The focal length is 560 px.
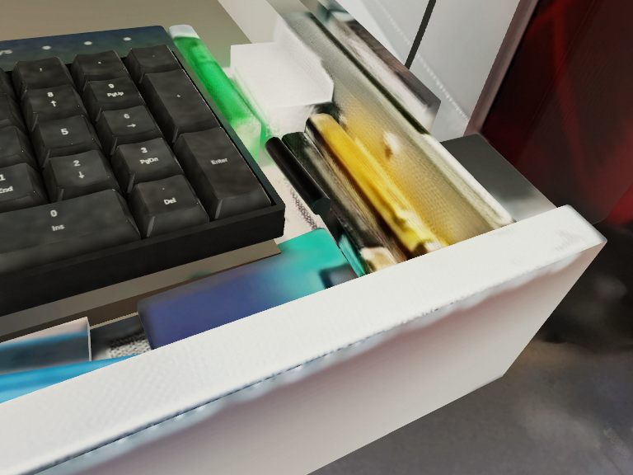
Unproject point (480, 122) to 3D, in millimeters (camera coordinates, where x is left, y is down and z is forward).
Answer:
(-267, -188, 915)

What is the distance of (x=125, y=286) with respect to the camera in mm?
164

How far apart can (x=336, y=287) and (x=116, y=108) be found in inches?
4.07

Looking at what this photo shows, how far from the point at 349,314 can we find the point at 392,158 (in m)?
0.09

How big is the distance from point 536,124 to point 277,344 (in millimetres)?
817

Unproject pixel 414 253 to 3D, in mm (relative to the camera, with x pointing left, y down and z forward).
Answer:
(-32, 5, 183)

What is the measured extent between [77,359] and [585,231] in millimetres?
145

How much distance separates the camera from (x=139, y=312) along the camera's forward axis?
163mm

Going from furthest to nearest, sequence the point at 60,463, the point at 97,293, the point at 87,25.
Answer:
the point at 87,25
the point at 97,293
the point at 60,463

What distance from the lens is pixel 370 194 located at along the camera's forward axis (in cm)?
19.8

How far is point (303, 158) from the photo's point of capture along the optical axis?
0.21 m

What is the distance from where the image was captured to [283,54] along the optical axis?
25.2 centimetres

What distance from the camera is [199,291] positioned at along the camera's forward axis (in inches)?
6.62

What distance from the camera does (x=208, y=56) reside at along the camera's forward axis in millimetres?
228

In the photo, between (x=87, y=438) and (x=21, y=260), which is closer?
(x=87, y=438)

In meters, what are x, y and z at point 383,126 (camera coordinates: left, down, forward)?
(-0.024, -0.040, 0.203)

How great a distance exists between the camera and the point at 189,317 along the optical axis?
162 millimetres

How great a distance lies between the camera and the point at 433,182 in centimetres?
18.6

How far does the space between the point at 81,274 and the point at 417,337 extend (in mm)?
87

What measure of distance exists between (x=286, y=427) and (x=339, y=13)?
0.619 feet

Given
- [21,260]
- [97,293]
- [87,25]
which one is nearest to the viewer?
[21,260]

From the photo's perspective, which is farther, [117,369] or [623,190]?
[623,190]

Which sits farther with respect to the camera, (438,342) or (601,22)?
(601,22)
